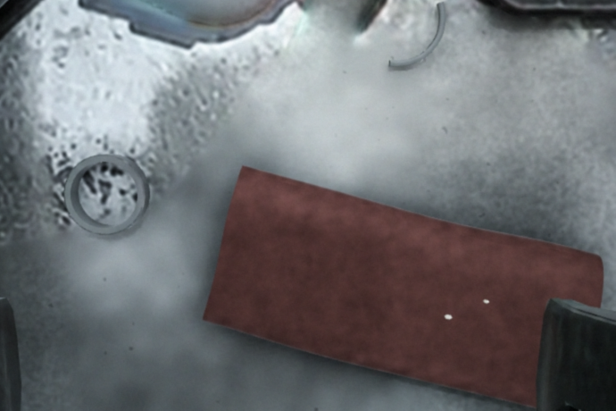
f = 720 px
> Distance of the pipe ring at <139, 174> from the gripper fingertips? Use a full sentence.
The pipe ring at <139, 174> sits 0.122 meters from the gripper's fingertips.
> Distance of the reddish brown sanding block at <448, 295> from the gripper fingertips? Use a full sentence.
The reddish brown sanding block at <448, 295> sits 0.109 meters from the gripper's fingertips.
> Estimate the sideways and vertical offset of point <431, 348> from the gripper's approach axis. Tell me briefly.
You'd move 0.039 meters right and 0.051 meters down.
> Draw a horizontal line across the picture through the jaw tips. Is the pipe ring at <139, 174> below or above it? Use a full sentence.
In the picture, the pipe ring at <139, 174> is above the jaw tips.
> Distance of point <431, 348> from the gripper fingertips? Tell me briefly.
Point <431, 348> sits 0.111 meters from the gripper's fingertips.
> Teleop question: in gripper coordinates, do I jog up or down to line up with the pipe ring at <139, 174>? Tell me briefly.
Go down.
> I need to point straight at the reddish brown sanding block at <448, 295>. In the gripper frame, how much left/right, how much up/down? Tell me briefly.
Shift 0.043 meters right and 0.038 meters down.
